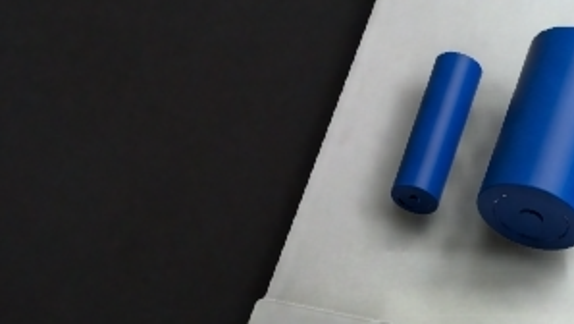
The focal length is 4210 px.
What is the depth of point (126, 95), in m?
1.28
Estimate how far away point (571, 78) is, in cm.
122.4
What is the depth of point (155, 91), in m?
1.28
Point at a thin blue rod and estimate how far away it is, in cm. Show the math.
Location: (440, 128)
Endpoints: (410, 212), (462, 54)
Apparent size = sqrt((462 - 410)^2 + (212 - 54)^2) = 166 px
Real size: about 5.1 cm
Distance from the camera = focal length * real size / apparent size = 4210 * 5.1 / 166 = 129.3 cm
